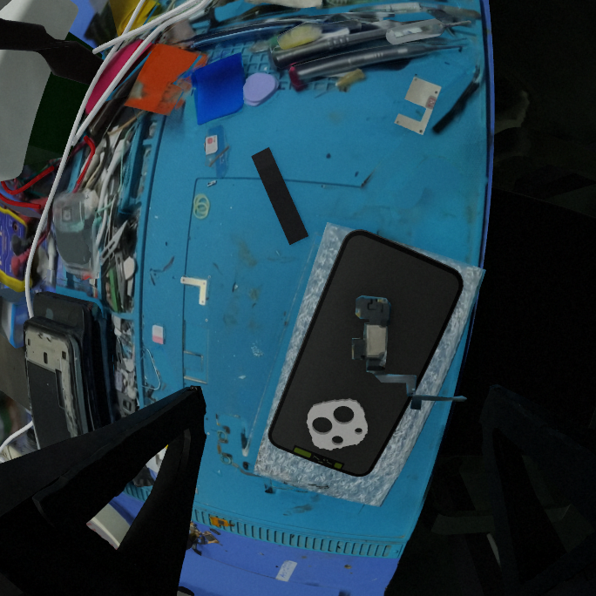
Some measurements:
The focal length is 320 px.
How much should the hand move in the plane perpendicular to the gripper's axis to point right at the bubble wrap bag @ (409, 430)? (Unit: inches)
=> 1.6 in to the right; 3.4 in down.
Estimate the straight-line distance from the gripper tips to the black phone screen @ (321, 351). (Unit: inches)
=> 3.4 in.
Tell me the gap between the fingertips and the disassembled phone screen @ (66, 418). (Unit: inches)
=> 8.5 in.
Along the gripper's axis, how far is the bubble wrap bag @ (409, 430) ahead of the jaws? (Unit: inches)
=> 2.5 in.
Say whether point (470, 282) is left of the gripper. (Y/N)
=> N.
In the gripper frame, how far must I translate up or down so I'm aligned with point (470, 282)? (Unit: inches)
=> 0.1 in up.
